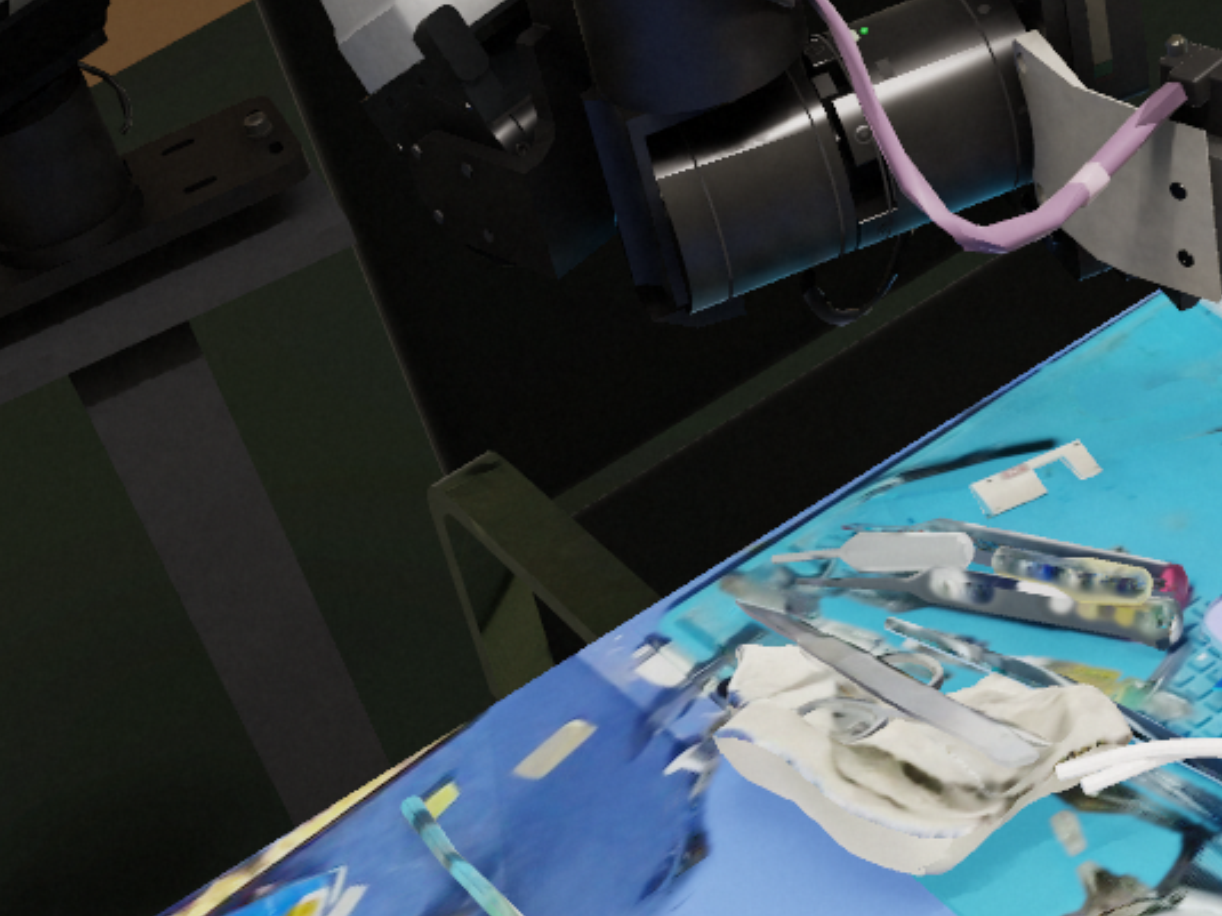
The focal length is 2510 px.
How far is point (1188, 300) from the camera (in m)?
0.697
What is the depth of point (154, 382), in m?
1.080
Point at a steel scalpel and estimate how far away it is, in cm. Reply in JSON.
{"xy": [862, 661], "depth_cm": 73.7}
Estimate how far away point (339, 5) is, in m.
0.706
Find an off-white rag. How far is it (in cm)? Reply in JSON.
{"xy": [946, 814], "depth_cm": 67.0}
